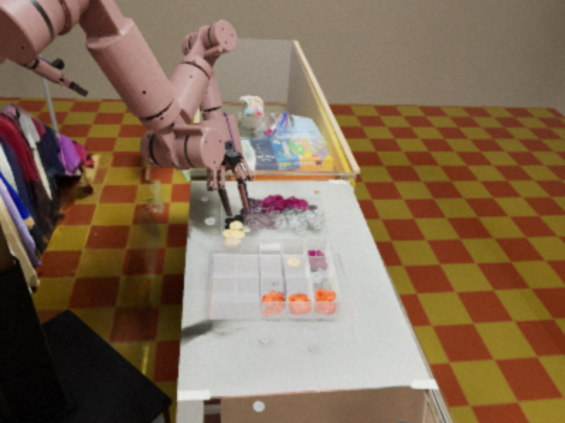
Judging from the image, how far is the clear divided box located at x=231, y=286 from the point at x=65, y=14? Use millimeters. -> ~523 mm
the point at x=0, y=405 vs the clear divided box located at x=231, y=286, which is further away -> It would be the point at x=0, y=405.
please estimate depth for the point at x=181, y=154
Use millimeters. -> I'd estimate 780 mm.
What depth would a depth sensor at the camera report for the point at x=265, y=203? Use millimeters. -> It's about 1141 mm away.
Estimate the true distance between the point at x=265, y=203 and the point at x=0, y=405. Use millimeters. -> It's about 968 mm.
